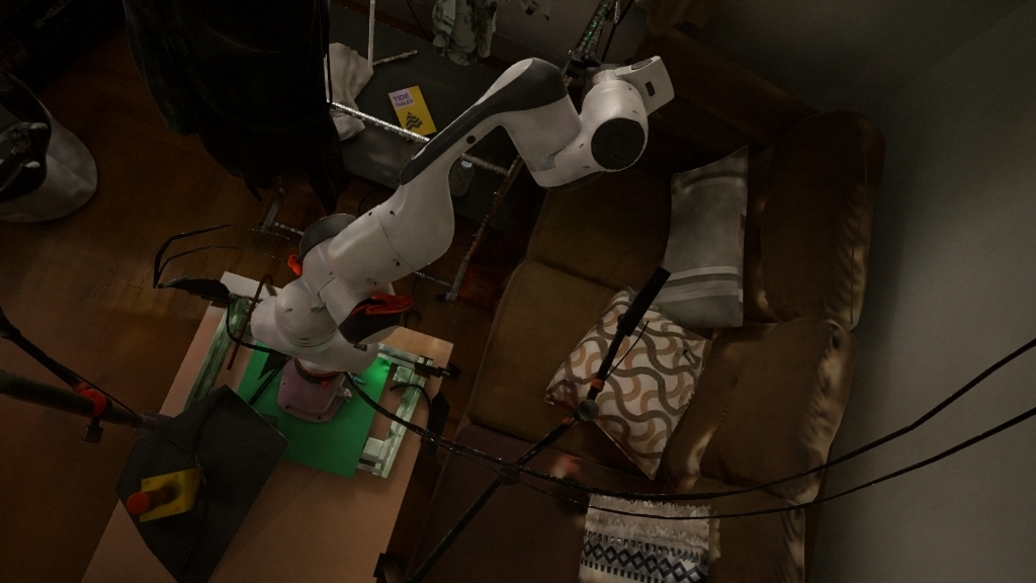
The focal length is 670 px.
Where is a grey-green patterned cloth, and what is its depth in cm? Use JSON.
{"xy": [460, 47], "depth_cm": 127.4}
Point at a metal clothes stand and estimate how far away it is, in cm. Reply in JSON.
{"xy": [487, 165], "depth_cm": 179.2}
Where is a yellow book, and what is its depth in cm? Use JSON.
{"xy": [418, 122], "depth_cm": 220.7}
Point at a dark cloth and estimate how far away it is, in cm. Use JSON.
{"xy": [268, 107], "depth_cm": 158.1}
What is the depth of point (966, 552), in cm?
158.4
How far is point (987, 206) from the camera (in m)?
1.86
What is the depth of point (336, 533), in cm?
161.5
